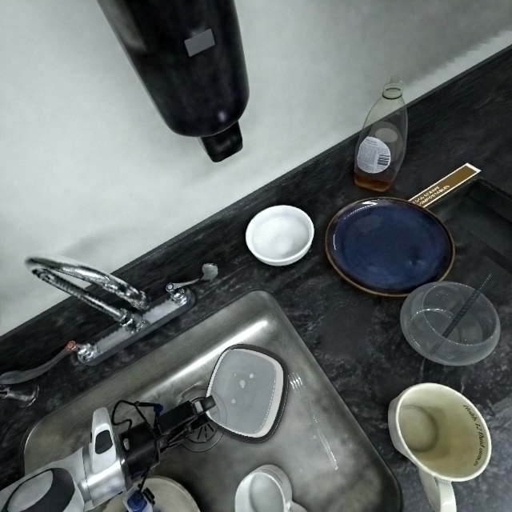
Operator: Hey, how wide's the small white bowl? Tell me briefly.
Robot: 13.5 cm or so.
Operator: Quick one: is the soap bottle at [380, 132] under 4 cm wide? (Y/N)
Robot: N.
Operator: Longest side of the soap bottle at [380, 132] — how long? Answer in a sentence.
Robot: It's 19.6 cm long.
